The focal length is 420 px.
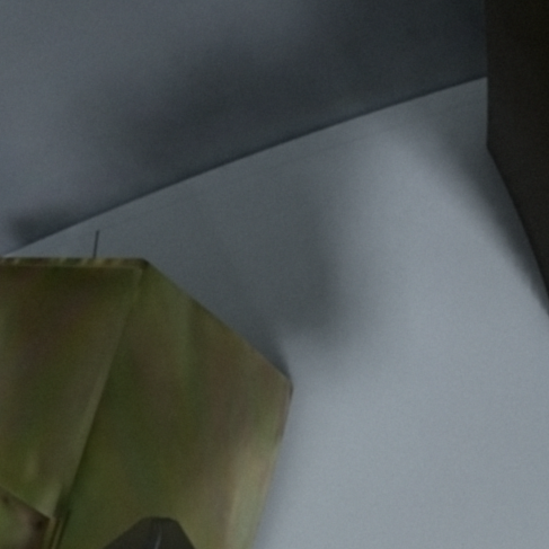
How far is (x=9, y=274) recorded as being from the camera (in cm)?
9.3

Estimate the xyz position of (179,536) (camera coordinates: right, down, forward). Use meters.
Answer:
(-0.013, 0.043, 0.059)

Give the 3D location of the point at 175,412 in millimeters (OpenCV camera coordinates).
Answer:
(-22, 32, 93)

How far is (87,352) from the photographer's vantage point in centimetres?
7.3

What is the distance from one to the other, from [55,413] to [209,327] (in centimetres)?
4.6

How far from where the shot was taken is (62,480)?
0.201 feet

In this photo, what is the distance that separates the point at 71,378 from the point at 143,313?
0.064ft

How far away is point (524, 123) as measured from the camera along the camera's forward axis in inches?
5.39

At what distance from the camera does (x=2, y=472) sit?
2.57 inches

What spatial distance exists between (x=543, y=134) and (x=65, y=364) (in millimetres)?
160

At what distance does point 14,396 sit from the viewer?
74 mm

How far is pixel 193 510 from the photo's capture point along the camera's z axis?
0.10m

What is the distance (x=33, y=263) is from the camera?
95 millimetres

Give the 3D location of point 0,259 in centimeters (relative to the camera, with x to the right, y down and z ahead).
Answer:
(-7.7, -0.4, 10.1)

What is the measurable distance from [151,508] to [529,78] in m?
0.17

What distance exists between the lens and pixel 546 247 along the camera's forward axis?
0.15 metres

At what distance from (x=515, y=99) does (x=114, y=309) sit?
0.522 ft
